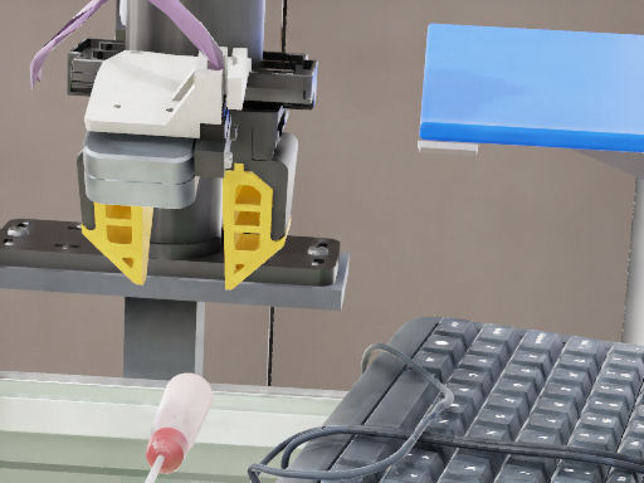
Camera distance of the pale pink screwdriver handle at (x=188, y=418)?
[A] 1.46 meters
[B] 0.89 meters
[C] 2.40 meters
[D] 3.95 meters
B
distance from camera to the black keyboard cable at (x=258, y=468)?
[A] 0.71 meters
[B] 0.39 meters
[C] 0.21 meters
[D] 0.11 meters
A
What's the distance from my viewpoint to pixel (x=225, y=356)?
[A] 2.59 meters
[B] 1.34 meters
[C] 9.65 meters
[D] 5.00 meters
A
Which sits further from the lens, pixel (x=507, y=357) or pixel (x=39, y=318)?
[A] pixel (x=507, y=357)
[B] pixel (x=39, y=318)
B
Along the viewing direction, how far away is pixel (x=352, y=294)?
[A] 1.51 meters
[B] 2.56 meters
B
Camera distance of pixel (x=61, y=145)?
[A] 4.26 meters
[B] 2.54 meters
B
